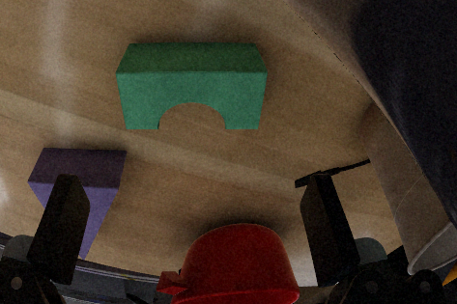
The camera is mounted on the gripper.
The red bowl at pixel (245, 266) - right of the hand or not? Yes
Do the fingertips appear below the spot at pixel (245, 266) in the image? No.
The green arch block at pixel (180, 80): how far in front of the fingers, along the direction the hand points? About 0.040 m along the axis.
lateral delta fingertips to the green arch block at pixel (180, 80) Roughly 0.007 m left.
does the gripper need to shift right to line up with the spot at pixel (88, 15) No
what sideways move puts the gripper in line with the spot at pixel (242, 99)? 0.024 m right to line up with the spot at pixel (242, 99).
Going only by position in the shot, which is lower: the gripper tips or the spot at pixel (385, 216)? In the shot, the spot at pixel (385, 216) appears lower than the gripper tips.
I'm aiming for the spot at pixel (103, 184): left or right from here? Easy: left.
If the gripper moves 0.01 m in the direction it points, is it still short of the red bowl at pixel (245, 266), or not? Yes
